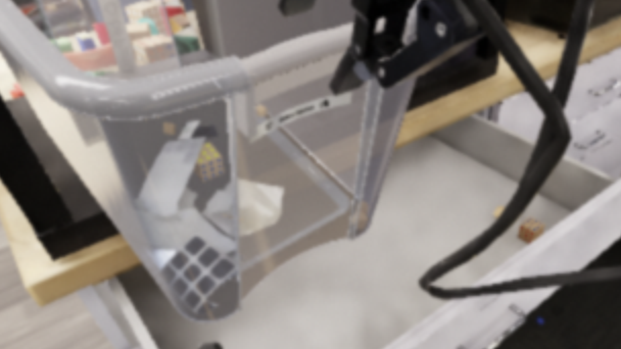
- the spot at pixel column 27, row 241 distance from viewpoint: 60 cm
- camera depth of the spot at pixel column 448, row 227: 76 cm
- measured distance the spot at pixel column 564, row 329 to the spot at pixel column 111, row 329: 129 cm
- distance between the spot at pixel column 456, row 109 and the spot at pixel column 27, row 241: 65 cm
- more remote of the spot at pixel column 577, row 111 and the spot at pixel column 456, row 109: The spot at pixel column 577, row 111
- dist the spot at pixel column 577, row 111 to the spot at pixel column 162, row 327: 101 cm
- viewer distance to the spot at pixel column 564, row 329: 131 cm
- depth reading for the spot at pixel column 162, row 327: 66 cm
